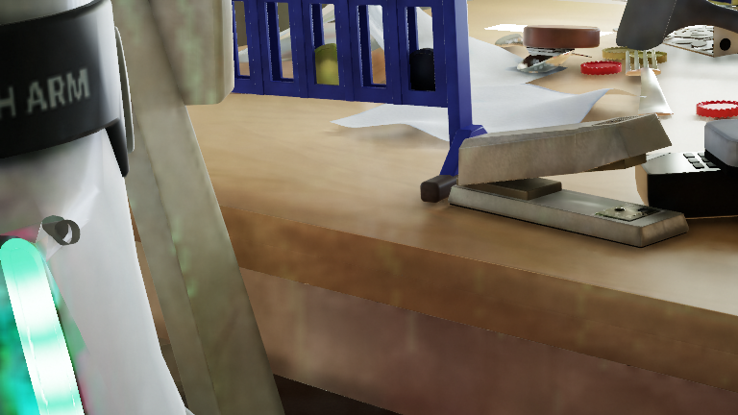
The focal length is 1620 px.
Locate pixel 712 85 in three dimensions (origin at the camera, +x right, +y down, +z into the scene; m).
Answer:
(0.255, -0.090, 1.199)

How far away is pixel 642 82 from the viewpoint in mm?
1166

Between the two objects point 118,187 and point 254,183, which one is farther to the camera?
point 254,183

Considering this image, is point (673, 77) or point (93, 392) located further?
point (673, 77)

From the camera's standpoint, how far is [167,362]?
5.551ft

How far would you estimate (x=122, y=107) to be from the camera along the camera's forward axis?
49.3 cm

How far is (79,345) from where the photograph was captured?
457 mm

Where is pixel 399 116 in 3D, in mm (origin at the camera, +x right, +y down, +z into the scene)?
(21, -64, 1133)

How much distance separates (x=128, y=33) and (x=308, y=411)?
1.726ft

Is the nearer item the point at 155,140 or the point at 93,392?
the point at 93,392

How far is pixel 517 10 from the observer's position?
165.1 cm

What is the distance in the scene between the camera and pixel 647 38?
4.327 ft

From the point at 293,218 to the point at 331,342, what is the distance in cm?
7.5

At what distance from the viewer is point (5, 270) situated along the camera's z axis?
439 mm

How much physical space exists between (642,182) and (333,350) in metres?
0.198

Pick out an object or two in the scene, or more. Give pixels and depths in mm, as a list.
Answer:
- red disc (705, 107): 1103 mm
- grey stapler (507, 183): 880 mm
- reddish-brown disc (555, 40): 1276 mm
- metal fork (652, 92): 1145 mm

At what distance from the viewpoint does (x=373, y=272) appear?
2.811 feet

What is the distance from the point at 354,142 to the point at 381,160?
0.202 ft
